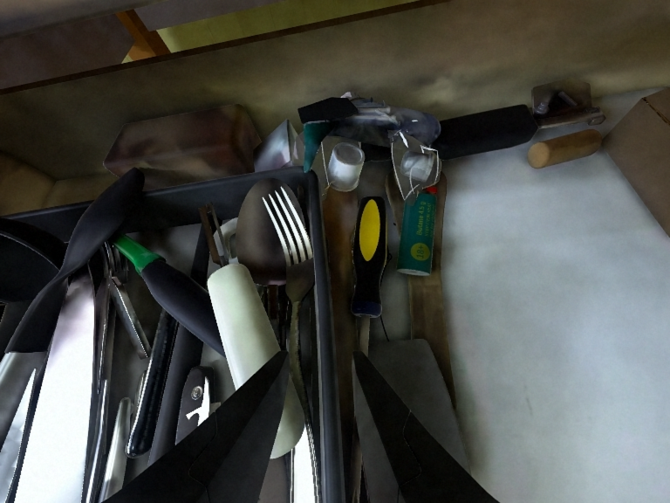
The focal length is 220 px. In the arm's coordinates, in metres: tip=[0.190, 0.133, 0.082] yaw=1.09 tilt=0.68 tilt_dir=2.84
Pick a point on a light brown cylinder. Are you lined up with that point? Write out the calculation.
Light brown cylinder: pixel (572, 142)
Where the gripper would land if lowered straight down: (329, 359)
Offset right in the picture ≈ 0.197 m
Offset up in the picture ≈ 0.161 m
Picture right, in the arm's axes = (cos(yaw), sin(yaw)) = (cos(1.09), sin(1.09)) = (0.462, 0.887)
Picture up, in the arm's axes = (-sin(yaw), cos(yaw)) = (-0.887, 0.462)
Move = offset right * picture right + offset up * picture up = 0.197 * (0.462, 0.887) + 0.161 * (-0.887, 0.462) = (-0.052, 0.249) m
New position = tip + move = (0.190, 0.133) + (-0.052, 0.249) = (0.138, 0.382) m
Distance to move = sqrt((-0.052)^2 + 0.249^2) = 0.254 m
Lined up (within 0.02 m)? 0.254 >= 0.02, so no
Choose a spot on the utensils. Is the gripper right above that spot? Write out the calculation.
Utensils: pixel (65, 419)
Where the gripper would land if lowered straight down: (329, 359)
Offset right in the picture ≈ -0.175 m
Offset up in the picture ≈ -0.037 m
Picture right, in the arm's axes = (cos(yaw), sin(yaw)) = (cos(1.09), sin(1.09)) = (0.462, 0.887)
Picture up, in the arm's axes = (-sin(yaw), cos(yaw)) = (-0.887, 0.462)
Move = offset right * picture right + offset up * picture up = -0.175 * (0.462, 0.887) + (-0.037) * (-0.887, 0.462) = (-0.048, -0.172) m
New position = tip + move = (0.190, 0.133) + (-0.048, -0.172) = (0.142, -0.039) m
Distance to move = sqrt((-0.048)^2 + (-0.172)^2) = 0.179 m
Lined up (within 0.02 m)? 0.179 >= 0.02, so no
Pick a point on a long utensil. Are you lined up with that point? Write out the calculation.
Long utensil: pixel (51, 298)
Where the gripper would land if lowered straight down: (329, 359)
Offset right in the picture ≈ -0.210 m
Offset up in the picture ≈ 0.039 m
Picture right, in the arm's axes = (cos(yaw), sin(yaw)) = (cos(1.09), sin(1.09)) = (0.462, 0.887)
Picture up, in the arm's axes = (-sin(yaw), cos(yaw)) = (-0.887, 0.462)
Move = offset right * picture right + offset up * picture up = -0.210 * (0.462, 0.887) + 0.039 * (-0.887, 0.462) = (-0.132, -0.168) m
New position = tip + move = (0.190, 0.133) + (-0.132, -0.168) = (0.058, -0.035) m
Distance to move = sqrt((-0.132)^2 + (-0.168)^2) = 0.214 m
Lined up (within 0.02 m)? 0.214 >= 0.02, so no
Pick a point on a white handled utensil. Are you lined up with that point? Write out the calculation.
White handled utensil: pixel (245, 312)
Where the gripper would land if lowered straight down: (329, 359)
Offset right in the picture ≈ -0.051 m
Offset up in the picture ≈ 0.026 m
Picture right, in the arm's axes = (cos(yaw), sin(yaw)) = (cos(1.09), sin(1.09)) = (0.462, 0.887)
Picture up, in the arm's axes = (-sin(yaw), cos(yaw)) = (-0.887, 0.462)
Move = offset right * picture right + offset up * picture up = -0.051 * (0.462, 0.887) + 0.026 * (-0.887, 0.462) = (-0.047, -0.033) m
New position = tip + move = (0.190, 0.133) + (-0.047, -0.033) = (0.143, 0.100) m
Distance to move = sqrt((-0.047)^2 + (-0.033)^2) = 0.057 m
Lined up (within 0.02 m)? 0.057 >= 0.02, so no
